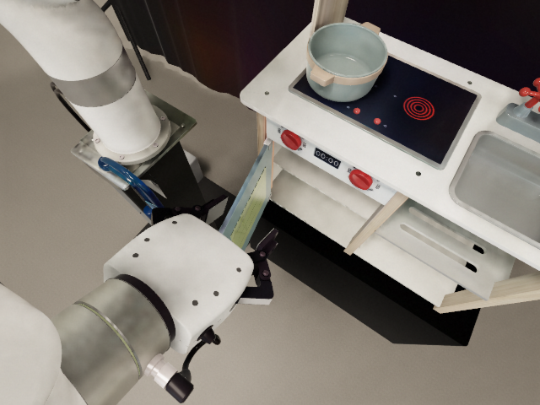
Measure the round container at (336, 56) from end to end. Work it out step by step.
Actual span ≈ 13.1 cm
Edges: (347, 22), (347, 102)
Span in the image = 102 - 22 = 80 px
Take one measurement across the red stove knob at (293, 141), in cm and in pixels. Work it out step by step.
Actual span ≈ 3.8 cm
Edges: (281, 133), (300, 146)
Span in the image = √((300 - 281)² + (146 - 133)²) = 23 px
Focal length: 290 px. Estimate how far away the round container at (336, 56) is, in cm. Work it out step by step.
Depth = focal length · actual span / span in the image = 290 · 13.1 / 80 = 47.5 cm
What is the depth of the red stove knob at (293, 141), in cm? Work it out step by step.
Depth = focal length · actual span / span in the image = 290 · 3.8 / 23 = 47.9 cm
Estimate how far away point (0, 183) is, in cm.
130.9
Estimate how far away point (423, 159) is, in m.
0.436
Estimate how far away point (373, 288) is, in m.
0.734
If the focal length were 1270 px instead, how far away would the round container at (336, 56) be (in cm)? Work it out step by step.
Depth = focal length · actual span / span in the image = 1270 · 13.1 / 80 = 208.0 cm
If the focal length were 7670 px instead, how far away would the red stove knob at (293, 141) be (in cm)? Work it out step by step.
Depth = focal length · actual span / span in the image = 7670 · 3.8 / 23 = 1267.2 cm
